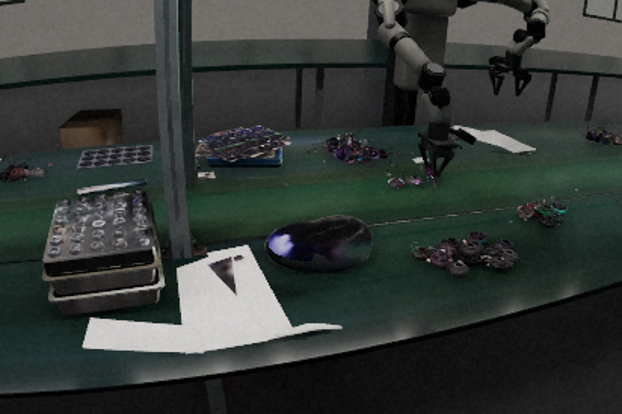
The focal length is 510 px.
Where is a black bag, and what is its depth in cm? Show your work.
Position in the image: (322, 234)
Edges: (267, 255), (372, 237)
Span in the image = √((372 − 267)² + (255 − 237)²) = 107 px
Physical span ≈ 20.9 cm
Depth = focal length × physical span / span in the image = 510 × 20.9 / 107 = 99.6 cm
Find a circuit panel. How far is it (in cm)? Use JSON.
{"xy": [252, 138], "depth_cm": 141.1}
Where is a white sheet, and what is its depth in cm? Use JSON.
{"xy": [206, 302], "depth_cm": 80.4}
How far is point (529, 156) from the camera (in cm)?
158.9
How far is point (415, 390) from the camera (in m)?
1.618
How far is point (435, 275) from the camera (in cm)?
93.2
